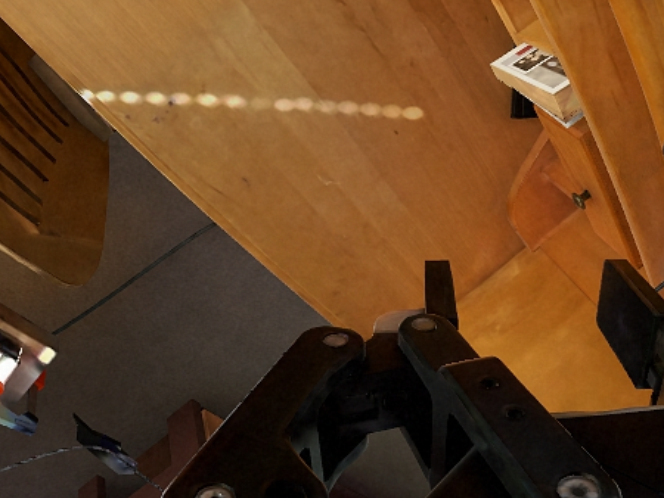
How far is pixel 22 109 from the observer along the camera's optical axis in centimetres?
68.9

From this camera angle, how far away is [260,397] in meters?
0.098

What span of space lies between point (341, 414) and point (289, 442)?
0.102ft

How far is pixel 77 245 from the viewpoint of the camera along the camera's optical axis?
2.207 ft

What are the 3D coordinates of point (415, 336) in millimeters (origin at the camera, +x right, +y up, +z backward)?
(16, -17, -115)

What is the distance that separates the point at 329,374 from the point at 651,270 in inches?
14.42

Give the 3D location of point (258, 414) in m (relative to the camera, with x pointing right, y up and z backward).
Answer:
(-0.012, -0.027, -0.093)

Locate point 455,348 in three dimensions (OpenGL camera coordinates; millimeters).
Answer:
(23, -19, -109)

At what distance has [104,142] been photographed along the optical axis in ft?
2.682

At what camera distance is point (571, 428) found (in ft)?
0.285

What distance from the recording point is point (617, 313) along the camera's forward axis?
0.143 metres

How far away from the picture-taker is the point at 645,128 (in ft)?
0.991

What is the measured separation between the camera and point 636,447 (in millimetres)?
80

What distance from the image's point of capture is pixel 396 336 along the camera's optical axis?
126mm
